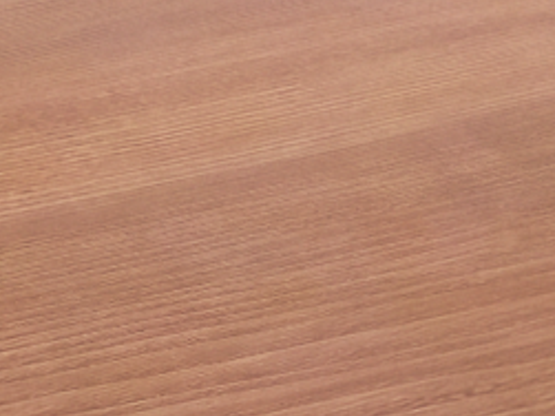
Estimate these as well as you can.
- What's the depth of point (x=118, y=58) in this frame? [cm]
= 39.5
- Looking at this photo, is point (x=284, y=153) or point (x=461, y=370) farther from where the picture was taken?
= point (x=284, y=153)
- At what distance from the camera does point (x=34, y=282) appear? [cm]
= 31.8
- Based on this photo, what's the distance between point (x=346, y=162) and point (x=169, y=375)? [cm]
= 8.6
